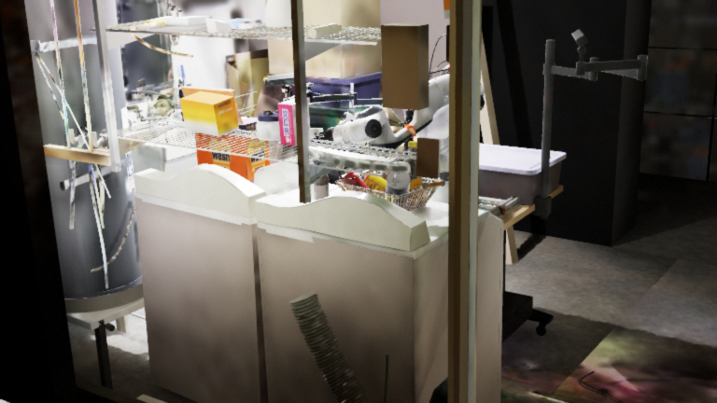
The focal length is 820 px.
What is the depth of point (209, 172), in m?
3.119
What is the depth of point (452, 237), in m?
2.143
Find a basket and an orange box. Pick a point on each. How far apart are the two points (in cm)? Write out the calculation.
Basket: pixel (427, 187), depth: about 293.0 cm
Orange box: pixel (197, 113), depth: about 296.3 cm
Gap in the image plane: about 86.7 cm
Depth gap = 296.3 - 293.0 = 3.3 cm
Total distance = sqrt(gap in the image plane^2 + depth gap^2) = sqrt(86.7^2 + 3.3^2) = 86.8 cm
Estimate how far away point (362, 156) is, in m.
2.485
